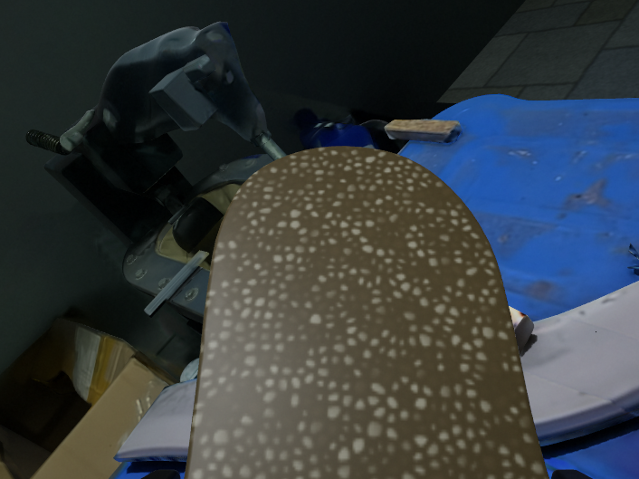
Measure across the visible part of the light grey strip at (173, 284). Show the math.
Physical span ~ 9.4 cm
Edge pixels: (147, 314), (204, 251)
Span in the image = sqrt((204 - 147)**2 + (314 - 251)**2) = 85 px
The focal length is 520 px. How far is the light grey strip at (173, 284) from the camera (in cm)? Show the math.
Distance from the camera = focal length * physical span / span in the image = 520 * 9.4 / 85 = 57.5 cm
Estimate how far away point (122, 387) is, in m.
0.654
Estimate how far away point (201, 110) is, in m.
0.434
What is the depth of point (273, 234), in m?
0.121
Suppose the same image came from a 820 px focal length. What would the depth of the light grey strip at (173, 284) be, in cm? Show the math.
Distance from the camera = focal length * physical span / span in the image = 820 * 9.4 / 85 = 90.7 cm
